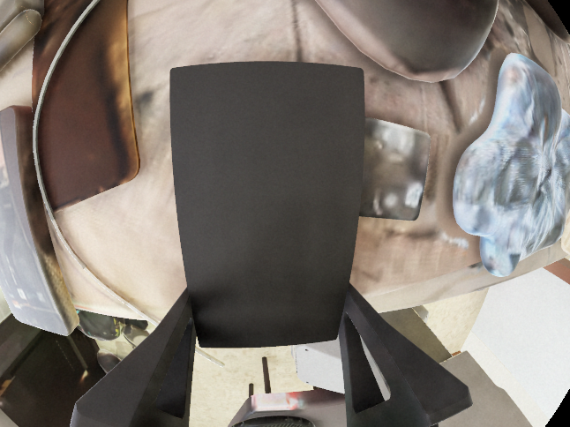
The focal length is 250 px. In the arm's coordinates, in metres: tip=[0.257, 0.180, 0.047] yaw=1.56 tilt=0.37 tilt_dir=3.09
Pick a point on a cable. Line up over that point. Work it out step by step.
Cable: at (93, 276)
Going straight down, the gripper lands at: (265, 274)
Gap right in the picture ≈ -0.104 m
Gap up in the picture ≈ -0.005 m
Picture right, in the arm's axes = (cos(yaw), sin(yaw)) = (cos(1.56), sin(1.56)) = (0.011, 1.000)
Picture up, in the arm's axes = (-sin(yaw), cos(yaw)) = (-1.000, 0.011)
Move = gap right × picture right + gap up × picture up = -0.104 × (0.011, 1.000) + (-0.005) × (-1.000, 0.011) = (0.004, -0.104) m
Goal = tip + move = (0.257, 0.180) + (0.004, -0.104) = (0.261, 0.076) m
Distance to move = √(0.004² + (-0.104)²) = 0.104 m
Lined up before moving (within 0.02 m)? 0.104 ≥ 0.02, so no
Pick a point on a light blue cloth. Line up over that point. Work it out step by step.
Light blue cloth: at (494, 175)
Going straight down, the gripper lands at: (265, 274)
Gap right in the picture ≈ 0.127 m
Gap up in the picture ≈ 0.063 m
Picture right, in the arm's axes = (cos(yaw), sin(yaw)) = (cos(1.56), sin(1.56)) = (0.011, 1.000)
Picture up, in the arm's axes = (-sin(yaw), cos(yaw)) = (-1.000, 0.011)
Move = gap right × picture right + gap up × picture up = 0.127 × (0.011, 1.000) + 0.063 × (-1.000, 0.011) = (-0.062, 0.128) m
Goal = tip + move = (0.257, 0.180) + (-0.062, 0.128) = (0.195, 0.308) m
Distance to move = √((-0.062)² + 0.128²) = 0.142 m
Lined up before moving (within 0.02 m)? 0.142 ≥ 0.02, so no
